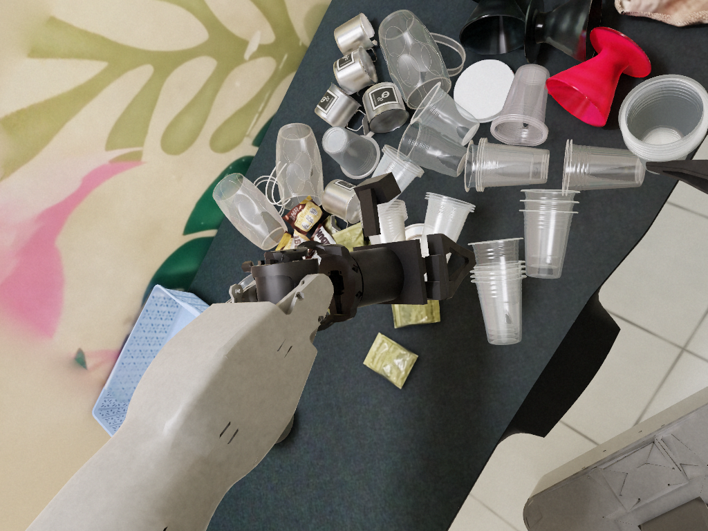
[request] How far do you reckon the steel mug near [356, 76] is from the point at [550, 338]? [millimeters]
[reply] 462 millimetres.
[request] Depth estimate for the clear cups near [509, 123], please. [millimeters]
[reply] 687 millimetres.
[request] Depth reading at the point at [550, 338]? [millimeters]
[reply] 638 millimetres.
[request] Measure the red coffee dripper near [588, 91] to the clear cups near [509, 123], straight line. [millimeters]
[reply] 124 millimetres.
